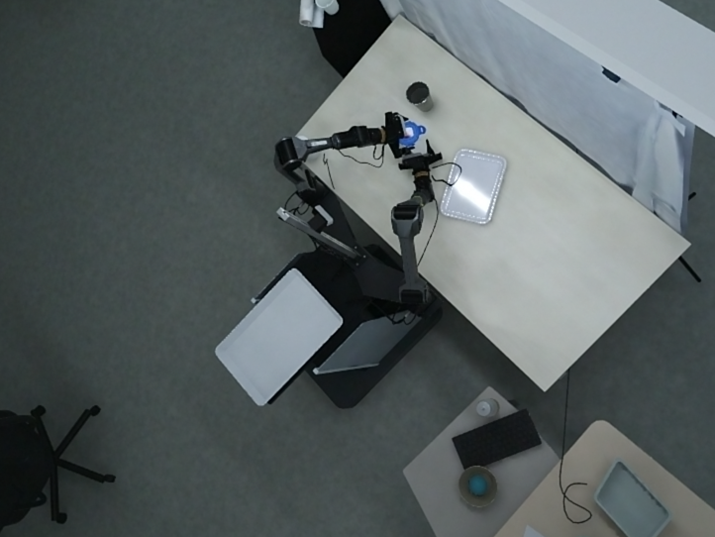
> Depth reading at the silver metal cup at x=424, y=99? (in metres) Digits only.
2.72
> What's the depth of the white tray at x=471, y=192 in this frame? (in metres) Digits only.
2.69
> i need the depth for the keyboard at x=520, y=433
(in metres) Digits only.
2.57
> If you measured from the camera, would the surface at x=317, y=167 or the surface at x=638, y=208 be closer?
surface at x=638, y=208
